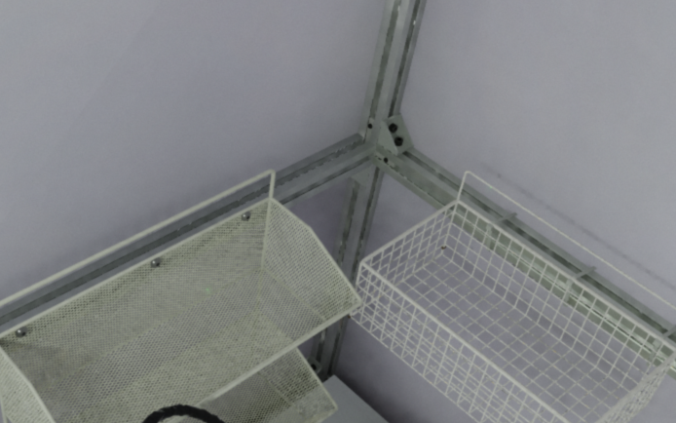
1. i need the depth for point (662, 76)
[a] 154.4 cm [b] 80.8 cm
[b] 80.8 cm
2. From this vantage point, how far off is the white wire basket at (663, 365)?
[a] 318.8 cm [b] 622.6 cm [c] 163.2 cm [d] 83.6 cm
[d] 83.6 cm
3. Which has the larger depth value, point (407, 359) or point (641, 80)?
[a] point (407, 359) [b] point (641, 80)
[a] point (407, 359)
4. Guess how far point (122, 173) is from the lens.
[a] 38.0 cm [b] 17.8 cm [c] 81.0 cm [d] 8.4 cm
[c] 81.0 cm
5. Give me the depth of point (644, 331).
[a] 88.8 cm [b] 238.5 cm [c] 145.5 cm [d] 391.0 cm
[a] 88.8 cm
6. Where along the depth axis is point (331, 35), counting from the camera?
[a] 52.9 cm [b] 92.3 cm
[b] 92.3 cm
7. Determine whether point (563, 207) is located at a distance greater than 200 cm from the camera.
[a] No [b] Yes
[a] No
